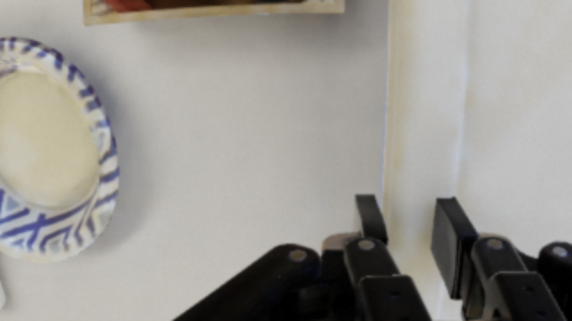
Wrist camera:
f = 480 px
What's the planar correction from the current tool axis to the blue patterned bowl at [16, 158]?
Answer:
The in-plane displacement from the gripper axis to the blue patterned bowl at [16, 158] amounts to 25.0 cm left and 2.1 cm down.
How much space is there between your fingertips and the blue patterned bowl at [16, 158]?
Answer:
About 28.2 cm from the blue patterned bowl at [16, 158].
